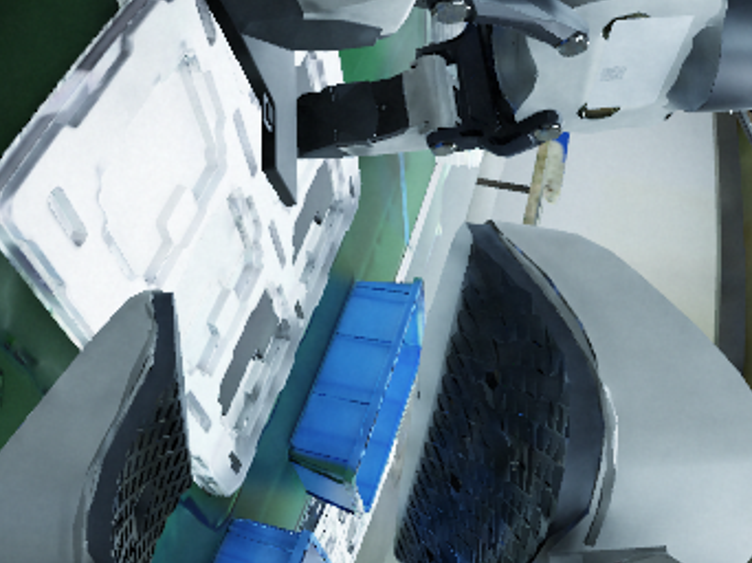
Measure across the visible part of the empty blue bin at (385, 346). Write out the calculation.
Real span ≈ 21.9 cm
Edge pixels: (322, 501), (400, 281)
Span in pixels = √((400 − 322)² + (501 − 281)²) = 233 px
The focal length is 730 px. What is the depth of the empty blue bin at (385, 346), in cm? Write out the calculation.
Distance from the camera = focal length × real span ÷ span in pixels = 730 × 21.9 ÷ 233 = 68.6 cm
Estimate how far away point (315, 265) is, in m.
0.545
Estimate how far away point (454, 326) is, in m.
0.066
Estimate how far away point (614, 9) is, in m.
0.147
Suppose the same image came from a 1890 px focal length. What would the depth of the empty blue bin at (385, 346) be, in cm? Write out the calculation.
Distance from the camera = focal length × real span ÷ span in pixels = 1890 × 21.9 ÷ 233 = 177.6 cm
